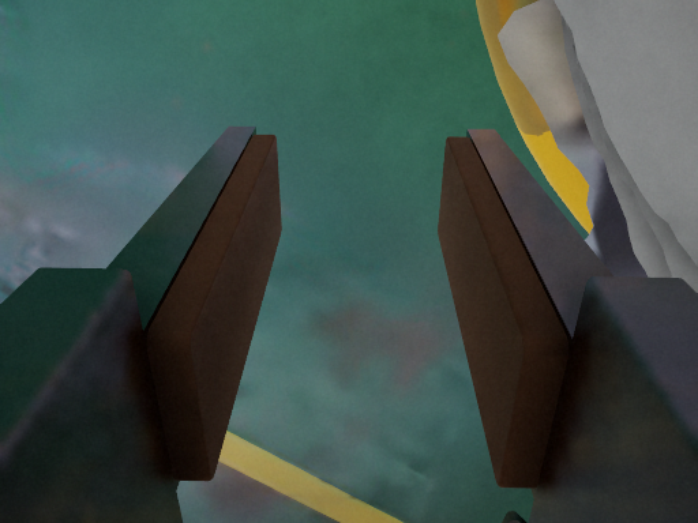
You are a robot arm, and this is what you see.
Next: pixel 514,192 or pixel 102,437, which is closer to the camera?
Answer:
pixel 102,437
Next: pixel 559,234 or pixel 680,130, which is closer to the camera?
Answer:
pixel 559,234
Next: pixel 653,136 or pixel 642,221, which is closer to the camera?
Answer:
pixel 653,136
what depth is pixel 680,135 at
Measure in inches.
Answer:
4.8
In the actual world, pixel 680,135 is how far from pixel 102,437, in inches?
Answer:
5.0
